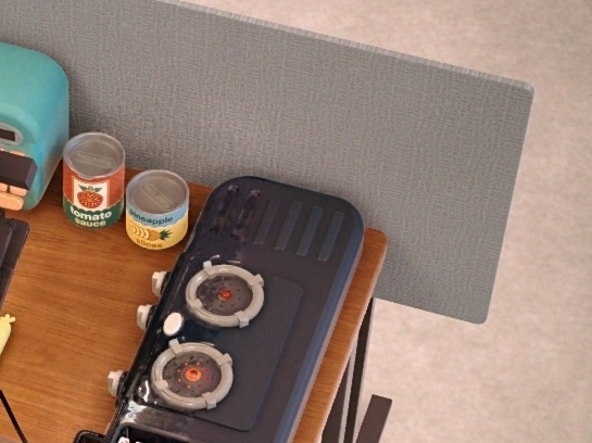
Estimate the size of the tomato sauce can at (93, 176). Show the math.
True size ≈ 10.5 cm
Endpoints: (93, 132), (93, 229)
Apparent size = 229 − 132 = 97 px
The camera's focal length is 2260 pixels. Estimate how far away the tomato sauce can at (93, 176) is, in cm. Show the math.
Depth = focal length × true size / apparent size = 2260 × 10.5 / 97 = 244.6 cm
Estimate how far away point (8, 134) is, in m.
2.361
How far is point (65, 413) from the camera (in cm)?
229.2
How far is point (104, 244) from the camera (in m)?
2.432
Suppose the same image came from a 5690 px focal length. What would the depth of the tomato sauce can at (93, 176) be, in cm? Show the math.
Depth = focal length × true size / apparent size = 5690 × 10.5 / 97 = 615.9 cm
